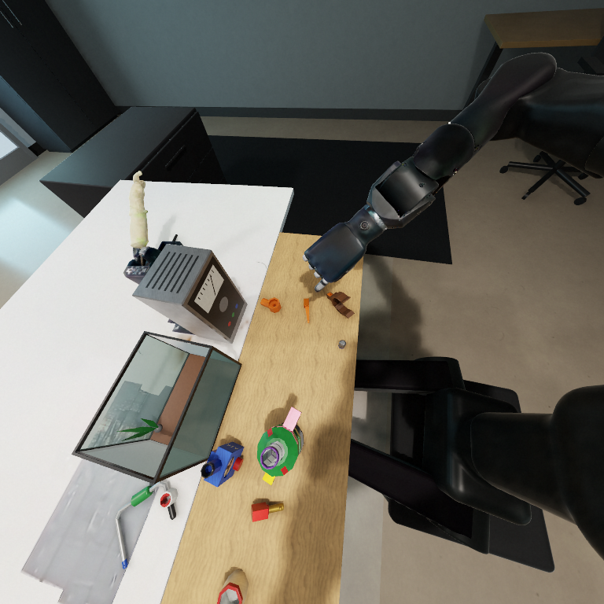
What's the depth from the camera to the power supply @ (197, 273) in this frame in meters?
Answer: I'd say 0.363 meters.
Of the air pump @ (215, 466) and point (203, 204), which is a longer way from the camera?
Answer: The more distant is point (203, 204).
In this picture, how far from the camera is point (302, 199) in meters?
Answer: Looks like 1.910 meters.
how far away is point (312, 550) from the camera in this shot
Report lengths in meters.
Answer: About 0.354 meters from the camera.
